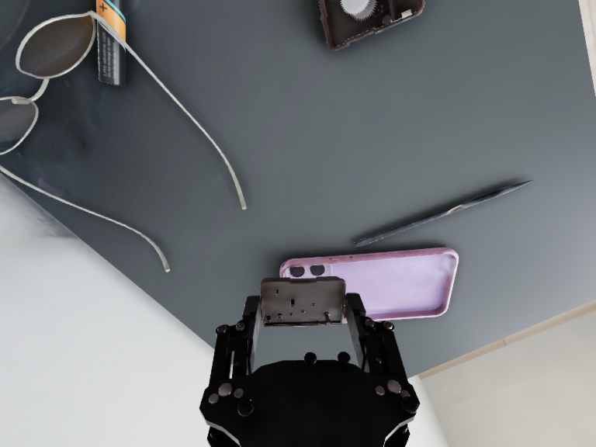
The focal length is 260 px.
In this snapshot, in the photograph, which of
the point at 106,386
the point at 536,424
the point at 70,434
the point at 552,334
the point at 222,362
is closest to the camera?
the point at 222,362

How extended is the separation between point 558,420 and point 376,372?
58.89 inches

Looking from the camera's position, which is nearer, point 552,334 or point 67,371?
point 67,371

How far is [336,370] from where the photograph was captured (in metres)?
0.121

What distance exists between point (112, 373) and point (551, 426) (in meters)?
1.540

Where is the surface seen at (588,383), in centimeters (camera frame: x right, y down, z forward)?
(116.0, 64.0, 105.3)

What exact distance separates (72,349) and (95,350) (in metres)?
0.016

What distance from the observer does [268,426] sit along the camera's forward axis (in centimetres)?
10.0

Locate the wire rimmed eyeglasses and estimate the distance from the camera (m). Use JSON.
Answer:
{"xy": [60, 51], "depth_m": 0.154}

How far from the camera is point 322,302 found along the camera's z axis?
7.02 inches

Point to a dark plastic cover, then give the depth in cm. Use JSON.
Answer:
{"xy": [296, 298], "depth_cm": 17.6}

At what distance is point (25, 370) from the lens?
174mm

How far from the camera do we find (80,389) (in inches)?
7.60

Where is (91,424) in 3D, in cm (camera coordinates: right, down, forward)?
(-14.8, 14.3, 18.8)

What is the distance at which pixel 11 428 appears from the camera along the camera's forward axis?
0.514 ft

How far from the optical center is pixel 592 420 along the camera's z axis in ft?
3.202

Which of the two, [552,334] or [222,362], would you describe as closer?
[222,362]

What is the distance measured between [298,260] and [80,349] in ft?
0.606

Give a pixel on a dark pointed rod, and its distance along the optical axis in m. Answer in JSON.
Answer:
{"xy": [420, 220], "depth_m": 0.222}

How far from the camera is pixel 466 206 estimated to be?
217 millimetres
